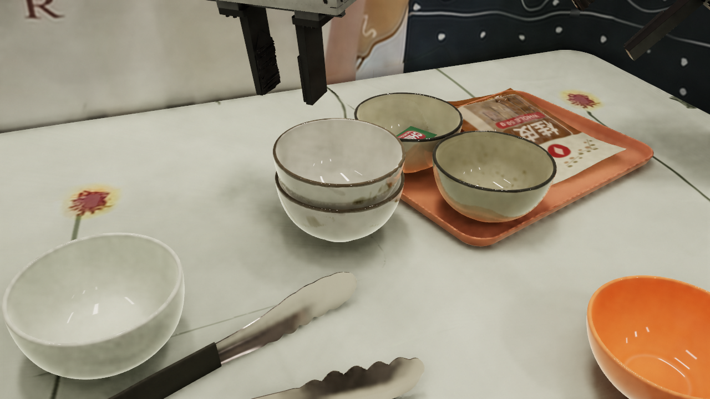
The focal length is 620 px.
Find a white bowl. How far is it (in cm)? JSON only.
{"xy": [50, 315], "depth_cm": 44.8}
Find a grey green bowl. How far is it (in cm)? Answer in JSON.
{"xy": [501, 192], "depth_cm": 53.0}
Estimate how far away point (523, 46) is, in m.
0.983
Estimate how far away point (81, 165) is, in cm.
66.5
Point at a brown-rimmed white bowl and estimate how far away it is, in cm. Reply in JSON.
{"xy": [303, 216], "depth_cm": 51.9}
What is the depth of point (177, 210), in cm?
60.0
